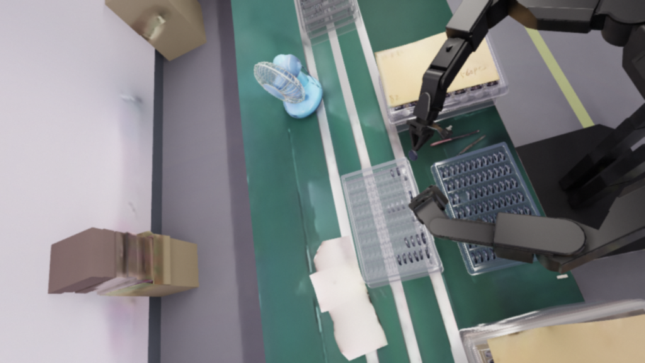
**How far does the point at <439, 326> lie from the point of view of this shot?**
3.7 ft.

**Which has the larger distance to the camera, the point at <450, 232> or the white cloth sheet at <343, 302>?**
The white cloth sheet at <343, 302>.

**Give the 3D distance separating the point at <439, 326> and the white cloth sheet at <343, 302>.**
1.1 ft.

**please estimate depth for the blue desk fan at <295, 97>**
4.7 ft.

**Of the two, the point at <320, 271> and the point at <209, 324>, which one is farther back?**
The point at <209, 324>.

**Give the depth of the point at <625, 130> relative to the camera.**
3.5 ft.

